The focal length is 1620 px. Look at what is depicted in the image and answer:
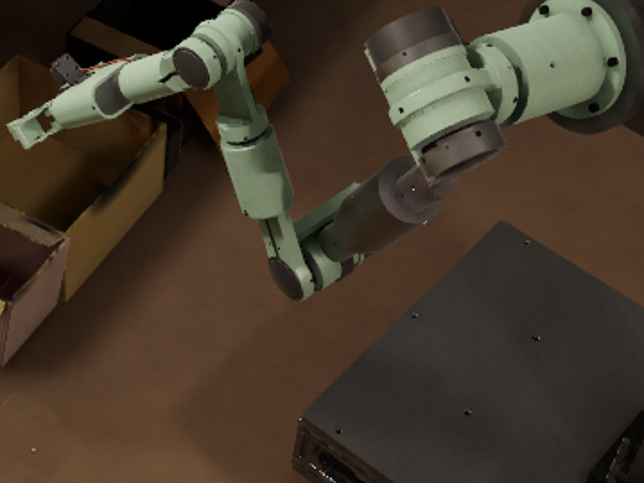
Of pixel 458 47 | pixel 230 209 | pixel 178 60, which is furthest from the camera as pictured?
pixel 230 209

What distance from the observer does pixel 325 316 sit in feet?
9.669

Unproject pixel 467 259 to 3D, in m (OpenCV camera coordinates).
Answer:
(0.230, 0.028, 2.589)

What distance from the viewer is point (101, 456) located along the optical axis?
269.2 centimetres

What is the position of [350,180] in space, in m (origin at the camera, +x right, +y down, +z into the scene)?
(0.056, -0.120, 3.182)

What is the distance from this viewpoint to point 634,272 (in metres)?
3.107

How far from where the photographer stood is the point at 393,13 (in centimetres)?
353.2

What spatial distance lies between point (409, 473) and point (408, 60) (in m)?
0.915

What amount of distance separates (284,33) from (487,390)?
126.7 centimetres

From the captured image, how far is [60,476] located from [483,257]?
779mm

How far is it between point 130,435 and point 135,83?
1091mm

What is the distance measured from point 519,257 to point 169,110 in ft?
2.754

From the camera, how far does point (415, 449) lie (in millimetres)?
2335

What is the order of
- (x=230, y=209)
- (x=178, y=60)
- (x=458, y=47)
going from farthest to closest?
1. (x=230, y=209)
2. (x=178, y=60)
3. (x=458, y=47)

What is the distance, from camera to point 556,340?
8.201ft

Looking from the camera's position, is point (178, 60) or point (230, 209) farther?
point (230, 209)

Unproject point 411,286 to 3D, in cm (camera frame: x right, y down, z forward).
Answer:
(16.6, 8.3, 301.9)

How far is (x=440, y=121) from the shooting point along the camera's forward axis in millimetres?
1533

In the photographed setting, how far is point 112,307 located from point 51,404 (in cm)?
23.7

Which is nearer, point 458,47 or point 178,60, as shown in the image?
point 458,47

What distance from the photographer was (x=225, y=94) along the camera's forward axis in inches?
69.47

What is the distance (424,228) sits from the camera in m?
3.119
